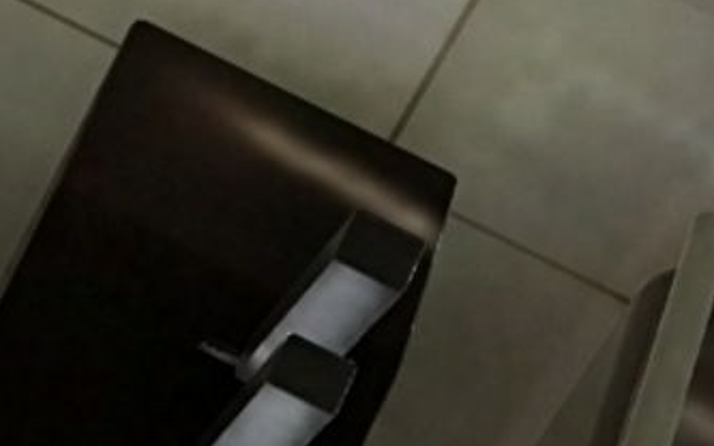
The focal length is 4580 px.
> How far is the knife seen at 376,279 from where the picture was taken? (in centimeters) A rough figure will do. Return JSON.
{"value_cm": 103}
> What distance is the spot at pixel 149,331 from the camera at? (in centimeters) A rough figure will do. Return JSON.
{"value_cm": 117}
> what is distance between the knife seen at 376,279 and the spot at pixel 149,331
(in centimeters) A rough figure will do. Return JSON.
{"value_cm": 15}
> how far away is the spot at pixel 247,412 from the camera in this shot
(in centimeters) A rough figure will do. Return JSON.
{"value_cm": 108}
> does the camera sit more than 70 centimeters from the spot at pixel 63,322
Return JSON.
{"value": true}
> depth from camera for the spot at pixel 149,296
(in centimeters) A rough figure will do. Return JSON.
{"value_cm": 117}
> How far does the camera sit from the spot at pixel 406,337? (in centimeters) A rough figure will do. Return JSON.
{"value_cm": 119}
